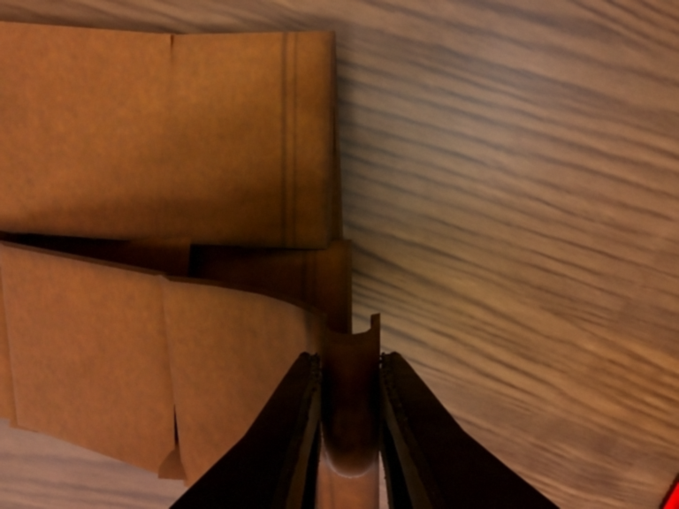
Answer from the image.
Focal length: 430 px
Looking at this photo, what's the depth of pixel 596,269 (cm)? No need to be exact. about 21cm
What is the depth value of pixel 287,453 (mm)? about 58mm
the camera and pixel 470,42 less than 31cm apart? yes
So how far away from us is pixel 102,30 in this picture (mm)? about 166mm
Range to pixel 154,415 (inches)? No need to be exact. about 6in
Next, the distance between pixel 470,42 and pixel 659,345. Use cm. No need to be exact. about 18cm
